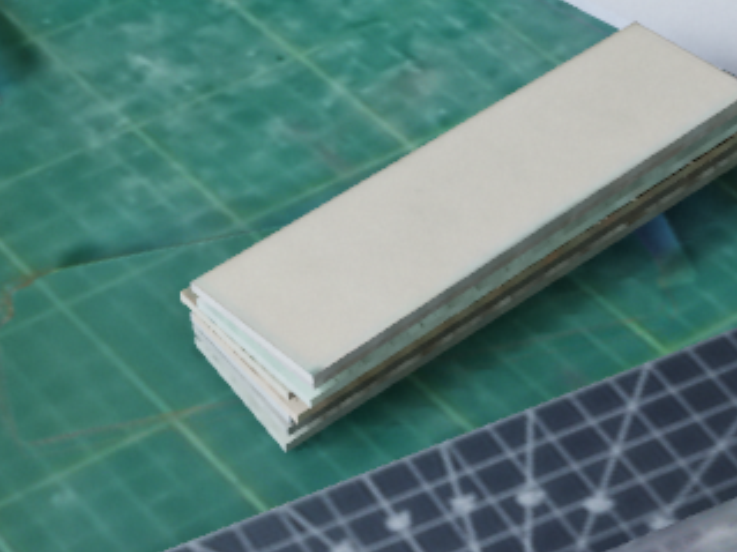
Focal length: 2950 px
Query: how far away is pixel 620,386 from the grey board strip at 486,218
I need it in inches. Number only.
Result: 2.3
Query: Between pixel 698,49 and pixel 564,446, what's the distance (inches)? Number only.
Result: 6.4
Query: From the camera's point of view, is pixel 698,49 more than 10 inches away? Write 1 for yes and 0 for no.
Result: 1
Query: If I'm looking through this camera, how far away is the grey board strip at 486,218 (inches)? Number only.
Result: 26.3
Query: Which one is less deep in the scene, pixel 440,483 or pixel 641,49?
Result: pixel 440,483
Query: the camera and pixel 666,409 more than 60 inches apart? Write 1 for yes and 0 for no.
Result: 0
